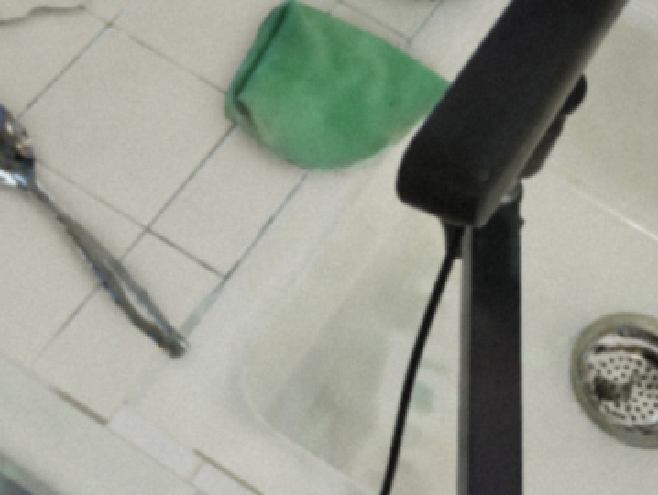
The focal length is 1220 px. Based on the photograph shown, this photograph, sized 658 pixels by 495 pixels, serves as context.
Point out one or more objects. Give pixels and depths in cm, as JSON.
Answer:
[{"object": "sink strainer basket", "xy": [633, 380], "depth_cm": 94.8}, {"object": "green cloth", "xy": [303, 85], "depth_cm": 76.3}]

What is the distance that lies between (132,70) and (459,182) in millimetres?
412

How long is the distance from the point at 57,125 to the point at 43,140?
14 millimetres

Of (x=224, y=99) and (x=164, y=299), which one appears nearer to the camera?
(x=164, y=299)

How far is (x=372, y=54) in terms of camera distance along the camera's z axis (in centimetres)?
79.1

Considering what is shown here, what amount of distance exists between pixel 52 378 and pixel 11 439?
4.0 centimetres

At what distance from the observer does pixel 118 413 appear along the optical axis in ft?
2.19

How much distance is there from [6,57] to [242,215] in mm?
187

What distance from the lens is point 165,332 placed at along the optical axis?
0.69 m

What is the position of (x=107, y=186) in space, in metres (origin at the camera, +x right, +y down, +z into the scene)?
(-0.134, -0.037, 0.737)

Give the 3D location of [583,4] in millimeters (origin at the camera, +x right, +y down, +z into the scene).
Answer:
(96, -92, 460)

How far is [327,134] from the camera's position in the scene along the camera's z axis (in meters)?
0.77

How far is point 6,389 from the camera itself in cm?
66.5

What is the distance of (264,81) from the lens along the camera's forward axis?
0.75 metres

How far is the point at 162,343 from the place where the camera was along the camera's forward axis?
0.69m

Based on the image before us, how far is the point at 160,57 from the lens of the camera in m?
0.79
